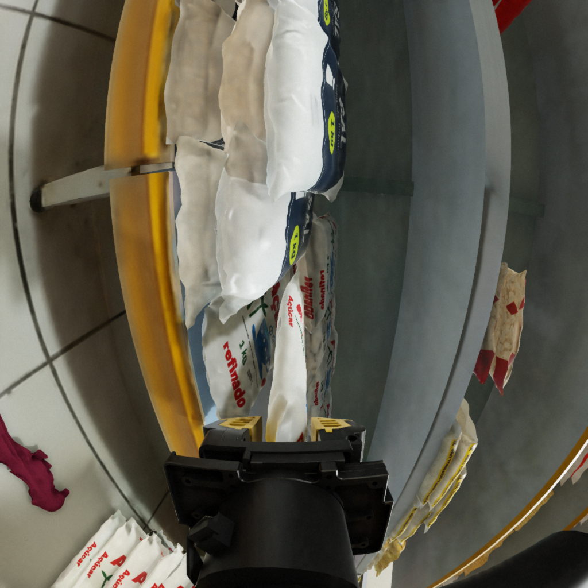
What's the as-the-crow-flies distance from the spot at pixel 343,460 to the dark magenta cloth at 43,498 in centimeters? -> 40.4 cm
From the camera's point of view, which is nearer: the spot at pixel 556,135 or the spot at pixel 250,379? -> The spot at pixel 250,379, I think.
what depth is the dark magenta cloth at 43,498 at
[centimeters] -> Approximately 20.0 cm.
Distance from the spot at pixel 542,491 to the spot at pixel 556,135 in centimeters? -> Estimated: 74.4 cm.
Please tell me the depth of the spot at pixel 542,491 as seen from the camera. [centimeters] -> About 32.3 cm from the camera.
